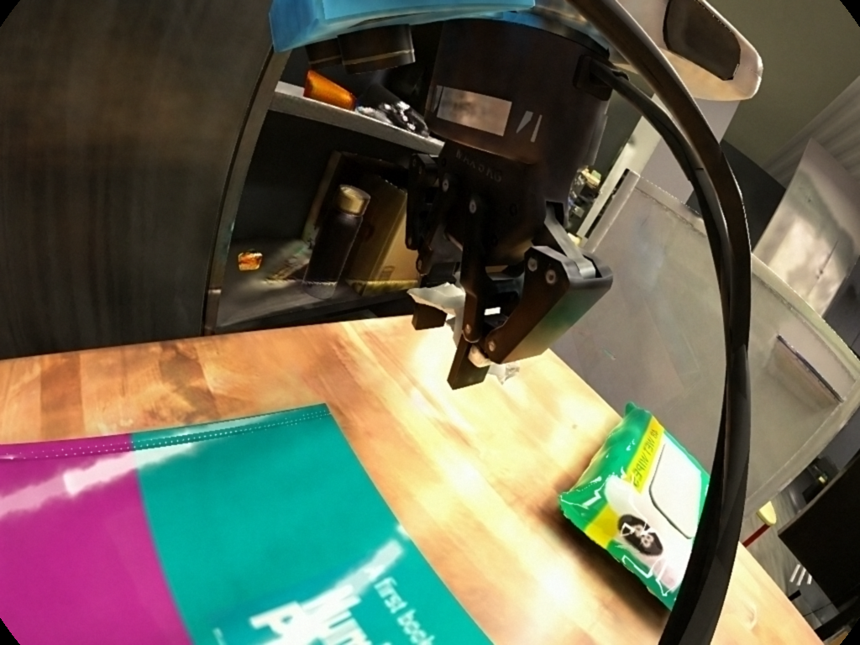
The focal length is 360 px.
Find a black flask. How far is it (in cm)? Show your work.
Position in the image: (331, 251)
Edges: (318, 235), (350, 248)
Span in pixels = √((350 - 318)² + (248 - 235)²) = 35 px
Real span ≈ 6.8 cm
Depth = focal length × real span / span in pixels = 360 × 6.8 / 35 = 69.9 cm
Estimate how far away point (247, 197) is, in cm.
70.8
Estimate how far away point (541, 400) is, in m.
0.34
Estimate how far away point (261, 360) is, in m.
0.22
